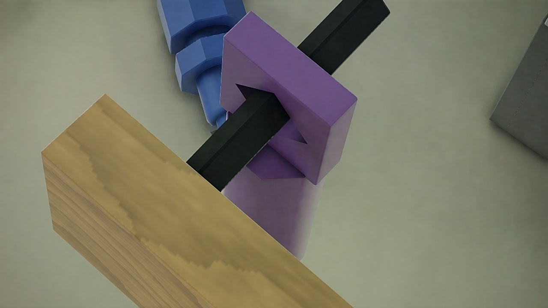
Input: Estimate the distance that separates the spot at pixel (x=246, y=8) and the board at (x=91, y=167). Use a full sentence.
Output: Taking depth into account, the spot at pixel (x=246, y=8) and the board at (x=91, y=167) are 0.223 m apart.
Input: Which of the two, the spot at pixel (x=522, y=149) or the board at (x=91, y=167), is further from the camera? Use a full sentence.
Output: Checking the spot at pixel (x=522, y=149) against the board at (x=91, y=167), the farther from the camera turns out to be the spot at pixel (x=522, y=149).
Input: Of the spot at pixel (x=246, y=8) and the spot at pixel (x=265, y=296), which lies nearer to the camera? Use a full sentence.
Output: Out of the spot at pixel (x=246, y=8) and the spot at pixel (x=265, y=296), closest to the camera is the spot at pixel (x=265, y=296).
Input: what is distance of the spot at pixel (x=445, y=6) to the camera
Use a full sentence.
Output: The range from the camera to the spot at pixel (x=445, y=6) is 0.398 m.
Input: Tell me if the spot at pixel (x=538, y=229) is nearer to the camera than 0.5 m. Answer yes or no.
Output: Yes.
Input: how far apart the spot at pixel (x=538, y=229) and the spot at pixel (x=438, y=117)
Use a full sentence.
Output: The distance of the spot at pixel (x=538, y=229) from the spot at pixel (x=438, y=117) is about 0.042 m.
Input: How far is the spot at pixel (x=438, y=117) from where the picture was taken? Use a full sentence.
Output: The spot at pixel (x=438, y=117) has a depth from the camera of 0.383 m.
Input: Is the camera more than 0.52 m away from the spot at pixel (x=198, y=34)? Answer yes or no.
Output: No.
